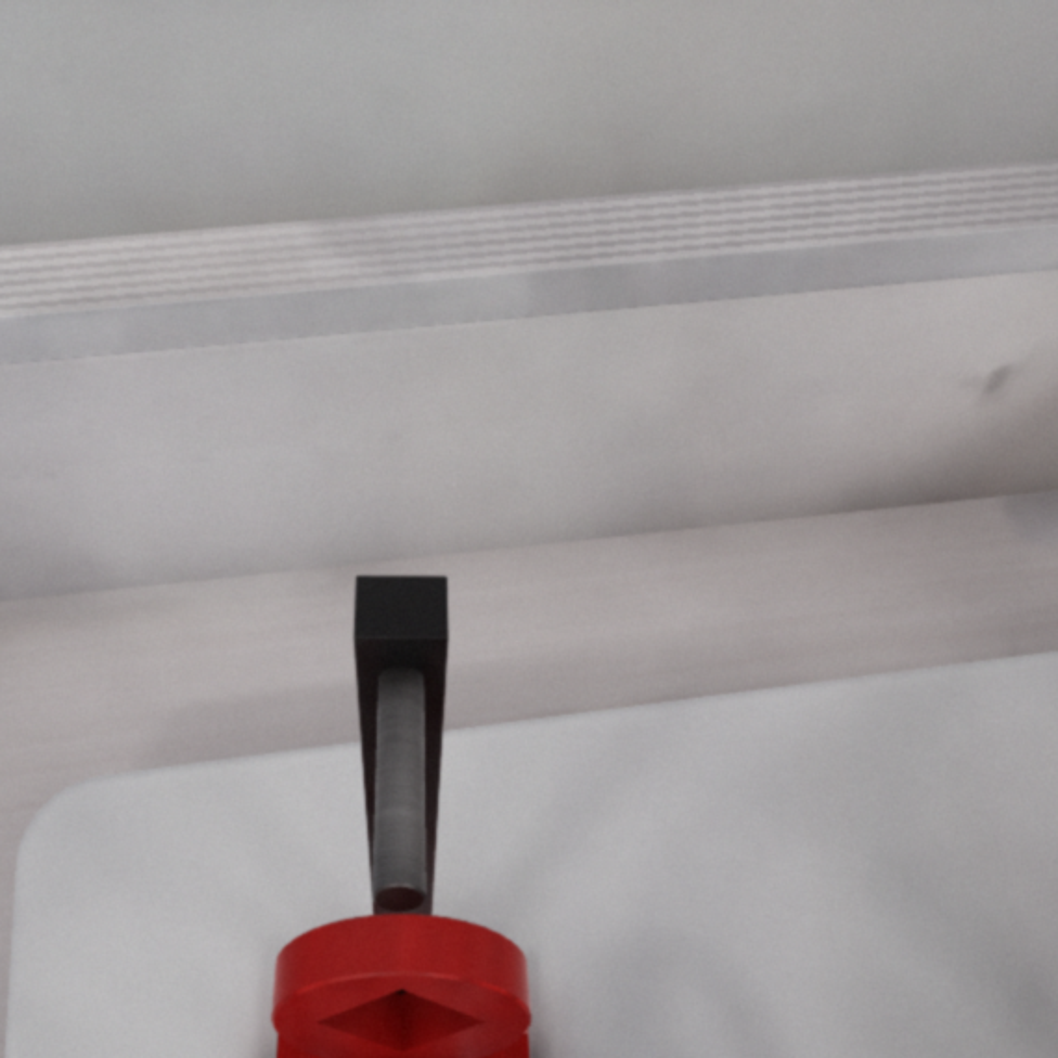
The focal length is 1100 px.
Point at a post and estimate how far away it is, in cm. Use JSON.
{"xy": [396, 643], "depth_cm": 13.9}
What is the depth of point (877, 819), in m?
0.335
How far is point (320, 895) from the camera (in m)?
0.322
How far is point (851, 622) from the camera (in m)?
0.446
